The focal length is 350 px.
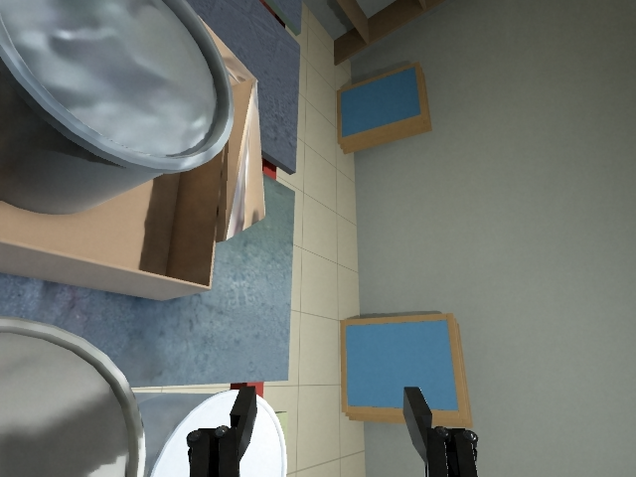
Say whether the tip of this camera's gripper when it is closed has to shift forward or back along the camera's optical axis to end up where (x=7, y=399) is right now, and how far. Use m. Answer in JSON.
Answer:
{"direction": "back", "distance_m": 0.043}

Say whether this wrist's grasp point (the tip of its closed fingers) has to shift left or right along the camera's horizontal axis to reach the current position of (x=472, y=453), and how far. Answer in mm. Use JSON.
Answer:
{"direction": "right", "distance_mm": 52}

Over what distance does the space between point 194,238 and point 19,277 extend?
0.591ft

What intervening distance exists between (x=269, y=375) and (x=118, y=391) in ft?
1.570

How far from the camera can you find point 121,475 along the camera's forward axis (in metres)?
0.149

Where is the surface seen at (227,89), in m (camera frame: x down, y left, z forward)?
(-0.151, 0.092, 0.352)

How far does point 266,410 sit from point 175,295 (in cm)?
20.0

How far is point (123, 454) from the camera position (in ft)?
0.497

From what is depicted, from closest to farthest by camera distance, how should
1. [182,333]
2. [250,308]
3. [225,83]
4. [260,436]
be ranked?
1. [260,436]
2. [225,83]
3. [182,333]
4. [250,308]

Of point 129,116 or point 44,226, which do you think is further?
point 44,226

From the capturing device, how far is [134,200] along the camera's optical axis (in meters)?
0.464

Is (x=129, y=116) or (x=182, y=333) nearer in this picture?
(x=129, y=116)

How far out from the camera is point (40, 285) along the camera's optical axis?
369 millimetres

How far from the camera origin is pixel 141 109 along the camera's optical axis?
0.284 meters

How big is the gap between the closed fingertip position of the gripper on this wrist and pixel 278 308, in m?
0.494

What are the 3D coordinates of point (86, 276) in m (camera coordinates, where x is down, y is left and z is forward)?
(0.039, 0.237, 0.357)

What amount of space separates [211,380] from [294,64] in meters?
0.768

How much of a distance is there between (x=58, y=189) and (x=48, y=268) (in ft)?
0.255

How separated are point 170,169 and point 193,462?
21.9 centimetres

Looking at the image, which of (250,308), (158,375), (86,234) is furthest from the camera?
(250,308)

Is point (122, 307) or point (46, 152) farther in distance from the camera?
point (122, 307)

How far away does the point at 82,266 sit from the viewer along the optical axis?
324 mm

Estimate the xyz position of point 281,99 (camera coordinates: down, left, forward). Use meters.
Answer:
(-0.324, 0.085, 0.813)

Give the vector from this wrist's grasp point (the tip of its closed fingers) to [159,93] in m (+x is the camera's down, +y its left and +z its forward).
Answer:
(-0.205, 0.143, 0.132)

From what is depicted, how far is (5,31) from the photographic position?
207 mm

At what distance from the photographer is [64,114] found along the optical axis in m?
0.223

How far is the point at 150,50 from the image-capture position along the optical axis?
0.997 ft
